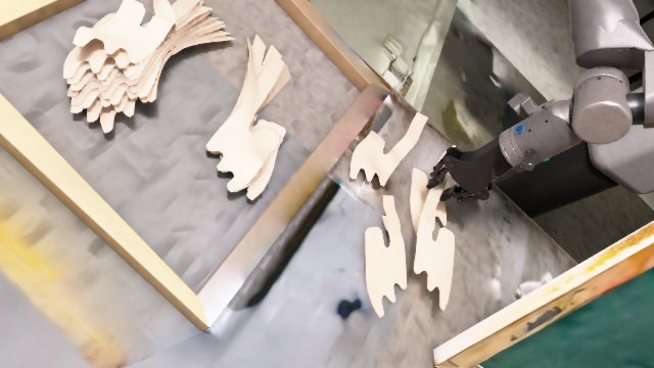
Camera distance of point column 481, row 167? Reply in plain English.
From the viewpoint of this photo, point column 481, row 167 is 64.4 centimetres away.
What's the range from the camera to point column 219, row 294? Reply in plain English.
As far as I can tell, point column 219, row 294 is 49.6 centimetres from the camera.
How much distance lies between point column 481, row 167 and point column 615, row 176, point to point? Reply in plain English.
The distance of point column 481, row 167 from point column 615, row 176 is about 47.7 centimetres.
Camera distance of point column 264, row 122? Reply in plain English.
The depth of point column 264, row 122 is 64.6 centimetres.
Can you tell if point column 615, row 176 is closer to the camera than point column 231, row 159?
No.
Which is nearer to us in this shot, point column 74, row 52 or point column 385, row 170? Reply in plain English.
Between point column 74, row 52 and point column 385, row 170, the lens is nearest to point column 74, row 52.
